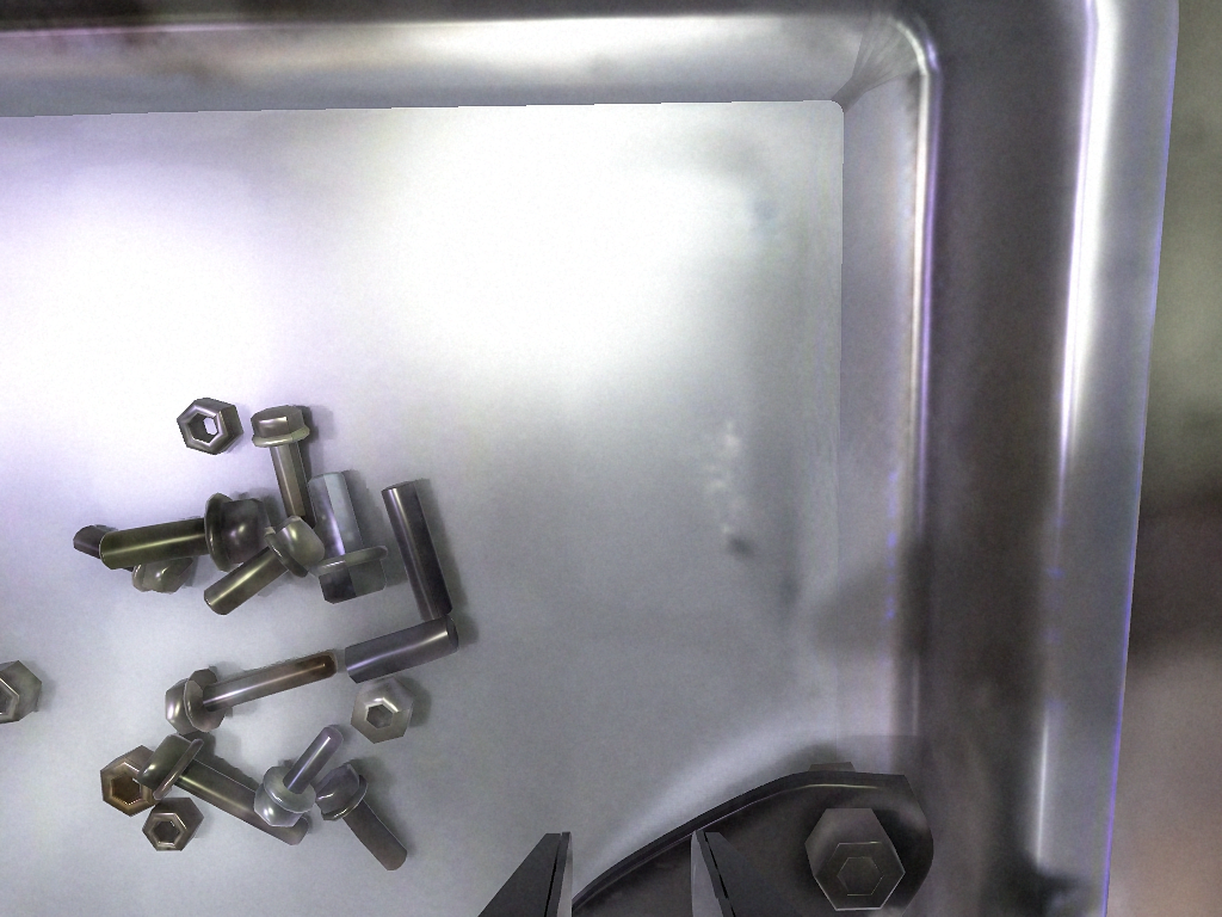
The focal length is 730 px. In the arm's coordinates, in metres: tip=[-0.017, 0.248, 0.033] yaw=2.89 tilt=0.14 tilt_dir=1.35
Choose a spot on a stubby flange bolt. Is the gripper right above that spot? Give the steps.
Stubby flange bolt: at (344, 577)
Where the gripper would land: (621, 627)
Offset right in the picture ≈ -0.038 m
Offset up in the picture ≈ 0.011 m
Picture right, in the arm's axes = (cos(yaw), sin(yaw)) = (cos(2.89), sin(2.89)) = (-0.969, 0.249)
Picture up, in the arm's axes = (-sin(yaw), cos(yaw)) = (-0.249, -0.969)
Move = offset right × picture right + offset up × picture up = -0.038 × (-0.969, 0.249) + 0.011 × (-0.249, -0.969) = (0.034, -0.020) m
New position = tip + move = (-0.017, 0.248) + (0.034, -0.020) = (0.017, 0.228) m
Distance to move = √(0.034² + (-0.020)²) = 0.039 m
Lined up (within 0.02 m)? 0.039 ≥ 0.02, so no
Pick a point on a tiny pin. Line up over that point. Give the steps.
Tiny pin: at (426, 566)
Where the gripper would land: (621, 627)
Offset right in the picture ≈ -0.028 m
Offset up in the picture ≈ 0.011 m
Picture right, in the arm's axes = (cos(yaw), sin(yaw)) = (cos(2.89), sin(2.89)) = (-0.969, 0.249)
Picture up, in the arm's axes = (-sin(yaw), cos(yaw)) = (-0.249, -0.969)
Move = offset right × picture right + offset up × picture up = -0.028 × (-0.969, 0.249) + 0.011 × (-0.249, -0.969) = (0.024, -0.018) m
New position = tip + move = (-0.017, 0.248) + (0.024, -0.018) = (0.007, 0.230) m
Distance to move = √(0.024² + (-0.018)²) = 0.030 m
Lined up to begin with (within 0.02 m)? 0.030 ≥ 0.02, so no
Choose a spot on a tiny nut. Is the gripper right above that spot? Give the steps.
Tiny nut: at (189, 823)
Where the gripper would land: (621, 627)
Offset right in the picture ≈ -0.066 m
Offset up in the picture ≈ -0.029 m
Picture right, in the arm's axes = (cos(yaw), sin(yaw)) = (cos(2.89), sin(2.89)) = (-0.969, 0.249)
Picture up, in the arm's axes = (-sin(yaw), cos(yaw)) = (-0.249, -0.969)
Move = offset right × picture right + offset up × picture up = -0.066 × (-0.969, 0.249) + (-0.029) × (-0.249, -0.969) = (0.071, 0.012) m
New position = tip + move = (-0.017, 0.248) + (0.071, 0.012) = (0.054, 0.260) m
Distance to move = √(0.071² + 0.012²) = 0.072 m
Lined up (within 0.02 m)? 0.072 ≥ 0.02, so no
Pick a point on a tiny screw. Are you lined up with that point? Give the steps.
Tiny screw: at (298, 547)
Where the gripper would land: (621, 627)
Offset right in the picture ≈ -0.043 m
Offset up in the picture ≈ 0.016 m
Picture right, in the arm's axes = (cos(yaw), sin(yaw)) = (cos(2.89), sin(2.89)) = (-0.969, 0.249)
Picture up, in the arm's axes = (-sin(yaw), cos(yaw)) = (-0.249, -0.969)
Move = offset right × picture right + offset up × picture up = -0.043 × (-0.969, 0.249) + 0.016 × (-0.249, -0.969) = (0.038, -0.026) m
New position = tip + move = (-0.017, 0.248) + (0.038, -0.026) = (0.021, 0.222) m
Distance to move = √(0.038² + (-0.026)²) = 0.046 m
Lined up (within 0.02 m)? 0.046 ≥ 0.02, so no
